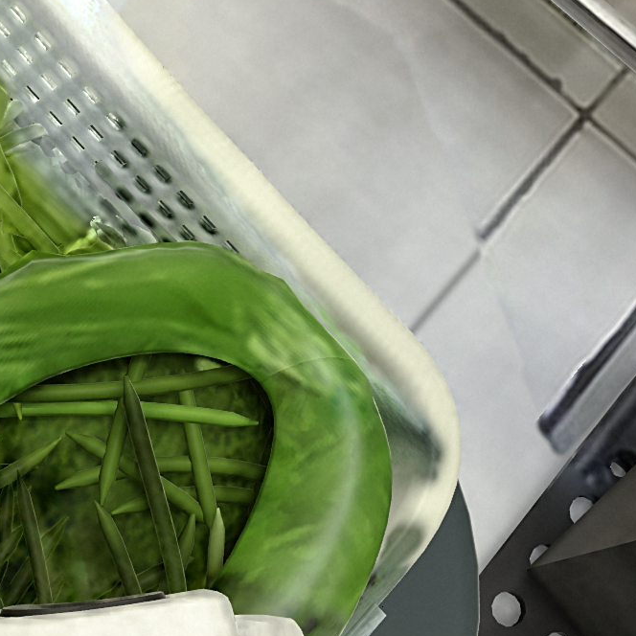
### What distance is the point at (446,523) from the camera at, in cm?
roughly 61.9 cm

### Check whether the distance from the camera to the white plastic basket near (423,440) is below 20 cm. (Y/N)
N

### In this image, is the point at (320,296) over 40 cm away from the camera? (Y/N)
Y

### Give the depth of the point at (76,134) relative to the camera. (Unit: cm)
roughly 52.3 cm

